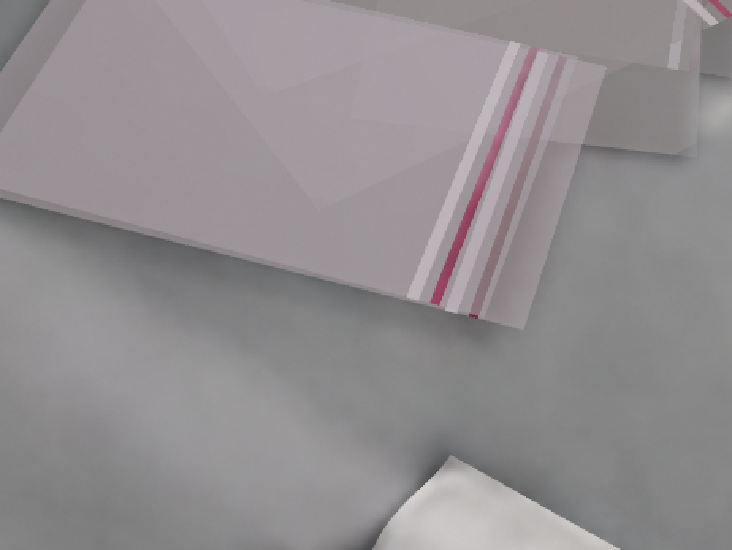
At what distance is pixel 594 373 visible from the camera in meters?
0.24

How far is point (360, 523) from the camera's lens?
0.22m

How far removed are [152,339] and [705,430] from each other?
0.318 ft

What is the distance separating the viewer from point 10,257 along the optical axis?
25.6 centimetres

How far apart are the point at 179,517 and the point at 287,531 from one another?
0.058 feet

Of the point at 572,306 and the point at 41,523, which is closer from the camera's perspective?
the point at 41,523

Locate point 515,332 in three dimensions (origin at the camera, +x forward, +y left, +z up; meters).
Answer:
(0.244, -0.027, -0.010)

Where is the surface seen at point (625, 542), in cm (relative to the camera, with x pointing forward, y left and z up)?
(21.8, -4.1, -4.3)

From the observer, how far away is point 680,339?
0.24 m

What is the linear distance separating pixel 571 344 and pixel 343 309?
0.04 metres

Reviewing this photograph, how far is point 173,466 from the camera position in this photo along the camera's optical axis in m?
0.23

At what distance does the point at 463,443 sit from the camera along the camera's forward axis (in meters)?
0.23

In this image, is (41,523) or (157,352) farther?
(157,352)

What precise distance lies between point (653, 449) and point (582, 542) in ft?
0.07

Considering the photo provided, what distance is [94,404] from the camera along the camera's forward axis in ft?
0.77

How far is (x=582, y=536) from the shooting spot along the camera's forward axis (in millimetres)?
217

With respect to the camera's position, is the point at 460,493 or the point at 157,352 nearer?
the point at 460,493

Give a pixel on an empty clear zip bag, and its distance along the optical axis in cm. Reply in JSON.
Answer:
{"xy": [560, 167], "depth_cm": 26.1}
